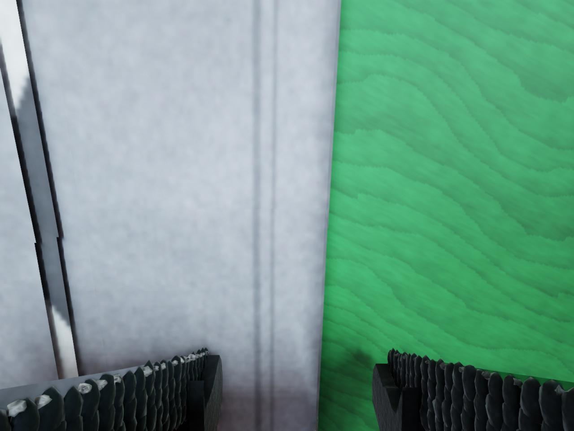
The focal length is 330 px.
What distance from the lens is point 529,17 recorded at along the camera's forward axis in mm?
76

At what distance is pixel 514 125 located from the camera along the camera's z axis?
0.269ft

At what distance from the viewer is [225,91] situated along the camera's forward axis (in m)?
0.076

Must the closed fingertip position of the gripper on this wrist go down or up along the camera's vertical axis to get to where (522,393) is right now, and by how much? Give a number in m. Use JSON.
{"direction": "up", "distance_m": 0.022}

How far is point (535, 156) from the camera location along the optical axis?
84 millimetres

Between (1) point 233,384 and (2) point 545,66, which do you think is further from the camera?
(1) point 233,384

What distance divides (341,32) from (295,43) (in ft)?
0.041

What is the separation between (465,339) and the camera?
3.87 inches

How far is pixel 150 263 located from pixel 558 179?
107mm

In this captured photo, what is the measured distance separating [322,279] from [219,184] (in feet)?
0.123

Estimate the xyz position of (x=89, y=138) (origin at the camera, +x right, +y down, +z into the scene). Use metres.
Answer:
(-0.046, -0.018, 0.077)

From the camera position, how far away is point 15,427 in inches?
1.07

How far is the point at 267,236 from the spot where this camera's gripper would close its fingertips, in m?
0.038

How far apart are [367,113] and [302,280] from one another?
47 millimetres

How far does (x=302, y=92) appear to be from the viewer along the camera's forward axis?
0.254 feet

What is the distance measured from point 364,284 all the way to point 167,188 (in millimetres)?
60

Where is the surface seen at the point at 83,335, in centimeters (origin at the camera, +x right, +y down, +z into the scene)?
(-5.5, 3.2, 9.0)

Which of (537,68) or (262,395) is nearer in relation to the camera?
(537,68)

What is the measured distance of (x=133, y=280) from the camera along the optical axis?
8.7 cm

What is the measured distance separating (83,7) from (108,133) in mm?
26

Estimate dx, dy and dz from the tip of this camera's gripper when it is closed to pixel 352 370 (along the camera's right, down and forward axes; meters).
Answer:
(0.018, 0.006, 0.018)

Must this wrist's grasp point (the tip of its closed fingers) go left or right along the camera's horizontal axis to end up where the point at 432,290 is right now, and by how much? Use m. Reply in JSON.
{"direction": "right", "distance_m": 0.039}

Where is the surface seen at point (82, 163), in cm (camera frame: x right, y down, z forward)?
(-4.8, -1.2, 7.8)

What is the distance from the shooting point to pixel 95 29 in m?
0.071
